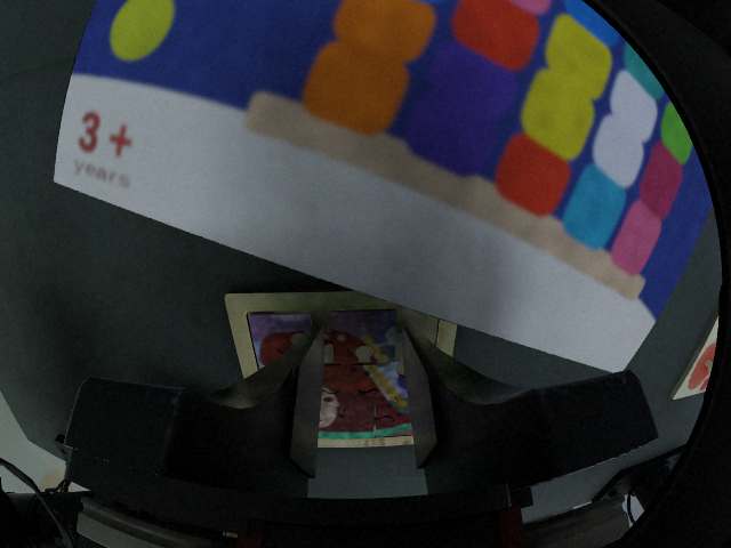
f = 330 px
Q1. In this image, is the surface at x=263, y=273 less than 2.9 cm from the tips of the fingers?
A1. no

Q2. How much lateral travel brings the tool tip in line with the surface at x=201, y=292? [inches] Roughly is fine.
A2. left by 3 in

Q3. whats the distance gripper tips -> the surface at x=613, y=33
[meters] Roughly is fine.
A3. around 0.15 m

